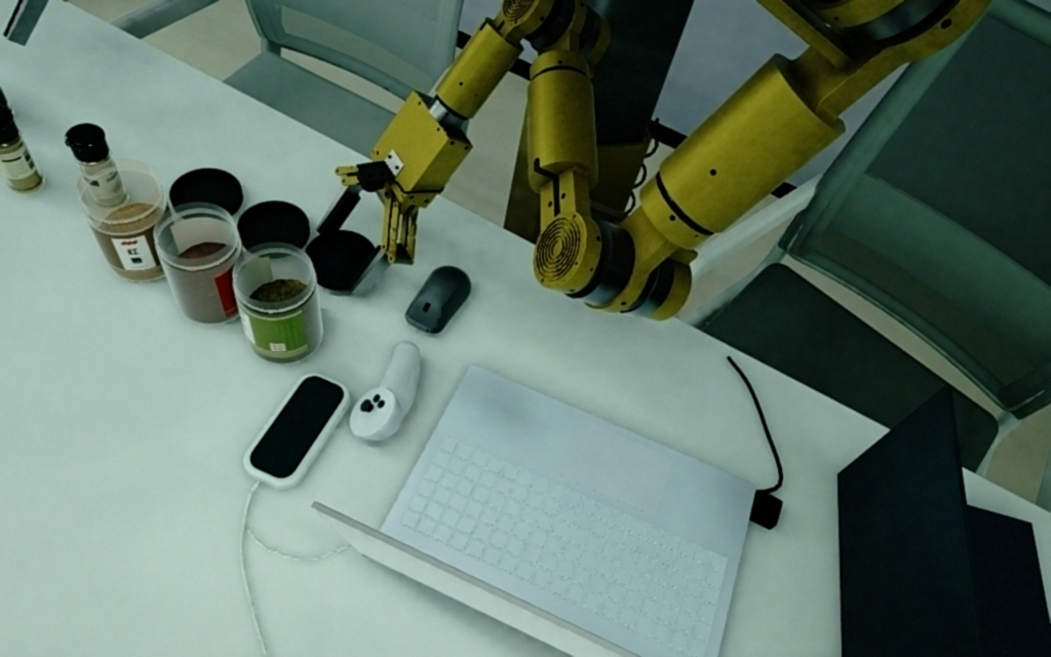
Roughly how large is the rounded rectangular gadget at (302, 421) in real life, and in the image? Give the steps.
Real size ≈ 13.0 cm
Edge pixels: (262, 481), (331, 378)
Apparent size = sqrt((331 - 262)^2 + (481 - 378)^2) = 124 px
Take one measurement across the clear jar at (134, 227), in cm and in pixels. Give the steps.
Real size ≈ 13.9 cm
Edge pixels: (104, 160), (158, 278)
Apparent size = sqrt((158 - 104)^2 + (278 - 160)^2) = 130 px
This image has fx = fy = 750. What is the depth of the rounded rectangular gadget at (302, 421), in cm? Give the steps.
Depth = focal length * real size / apparent size = 750 * 13.0 / 124 = 78.6 cm
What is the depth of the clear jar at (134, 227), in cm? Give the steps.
Depth = focal length * real size / apparent size = 750 * 13.9 / 130 = 80.2 cm
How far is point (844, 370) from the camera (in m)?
1.192
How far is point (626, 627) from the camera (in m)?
0.721
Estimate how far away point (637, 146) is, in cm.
114.3
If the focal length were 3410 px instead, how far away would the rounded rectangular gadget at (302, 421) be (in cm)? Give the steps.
Depth = focal length * real size / apparent size = 3410 * 13.0 / 124 = 357.5 cm
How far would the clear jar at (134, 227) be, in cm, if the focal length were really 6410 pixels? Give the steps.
Depth = focal length * real size / apparent size = 6410 * 13.9 / 130 = 685.4 cm
